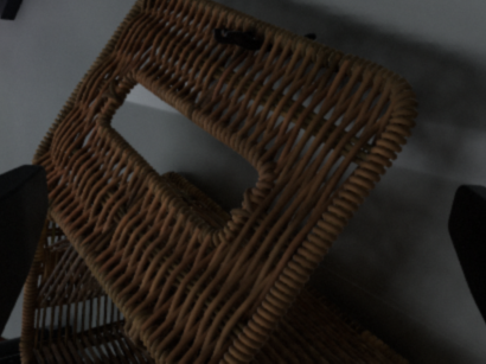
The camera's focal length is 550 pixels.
what in-plane offset gets the end effector aligned with the tan wicker box at (225, 314) in the wrist cam view
(A) 0 centimetres left and 7 centimetres up
(B) 0 centimetres left and 7 centimetres down
(B)
Euclidean distance, fingertips → point (223, 255)?
(A) 9 centimetres
(B) 6 centimetres
(A)
Looking down the gripper's axis, how far ahead of the tips is the tan wicker box at (225, 314)?
(A) 11 centimetres
(B) 5 centimetres
(B)
